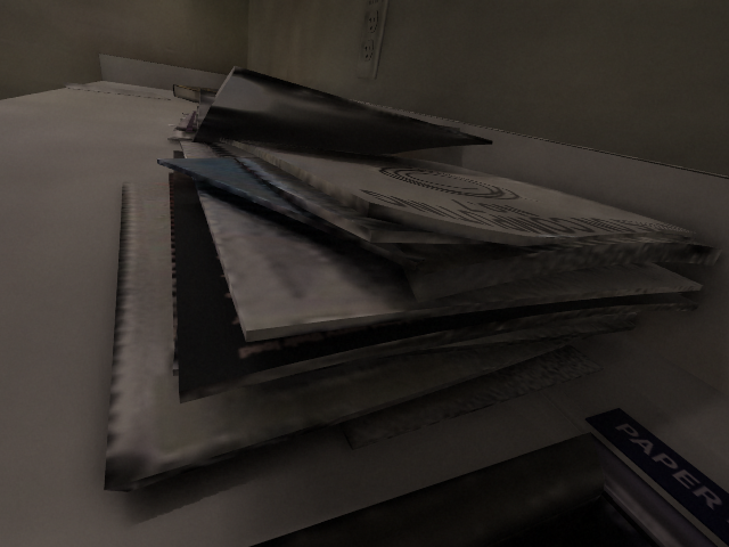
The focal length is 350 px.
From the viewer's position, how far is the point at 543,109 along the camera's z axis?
314mm

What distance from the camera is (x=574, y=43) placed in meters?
0.291

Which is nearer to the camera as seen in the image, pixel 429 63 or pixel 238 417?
pixel 238 417

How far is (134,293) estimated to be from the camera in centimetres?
16.6

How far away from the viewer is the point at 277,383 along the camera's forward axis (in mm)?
131

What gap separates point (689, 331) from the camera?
21.0 cm

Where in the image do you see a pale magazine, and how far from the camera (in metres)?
(509, 210), 0.157 metres

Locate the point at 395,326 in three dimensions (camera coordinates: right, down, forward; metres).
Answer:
(0.009, 0.017, 0.111)

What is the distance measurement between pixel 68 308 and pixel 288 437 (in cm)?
12.9

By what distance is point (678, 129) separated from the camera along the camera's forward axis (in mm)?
234

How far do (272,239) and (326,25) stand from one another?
2.668 feet

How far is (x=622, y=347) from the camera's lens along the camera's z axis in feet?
0.732

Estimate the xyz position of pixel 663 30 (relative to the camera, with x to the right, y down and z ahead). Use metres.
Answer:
(0.191, -0.156, 0.240)

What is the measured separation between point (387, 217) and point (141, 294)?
0.143m

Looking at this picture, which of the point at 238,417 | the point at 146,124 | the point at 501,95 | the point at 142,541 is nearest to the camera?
the point at 142,541

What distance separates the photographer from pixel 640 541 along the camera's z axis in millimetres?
121

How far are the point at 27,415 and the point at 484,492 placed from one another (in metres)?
0.153

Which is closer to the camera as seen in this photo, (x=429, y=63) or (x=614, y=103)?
(x=614, y=103)
